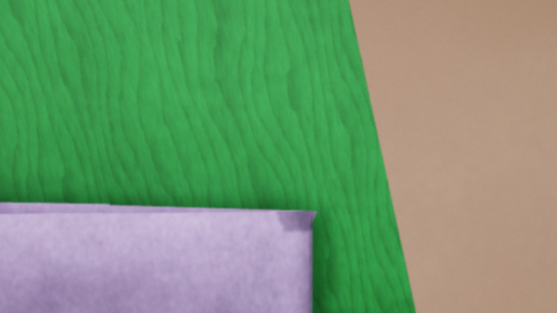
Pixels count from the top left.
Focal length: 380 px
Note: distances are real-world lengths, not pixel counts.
Question: how far apart pixel (27, 107) and pixel (63, 162)
No need to be exact.
Answer: Roughly 2cm

Question: From the camera, how far is pixel (299, 140)? No need to be exact.
Answer: Roughly 13cm

Question: Based on this photo, what's the distance between pixel (270, 308) and pixel (299, 140)? No need to be exact.
Answer: Roughly 5cm

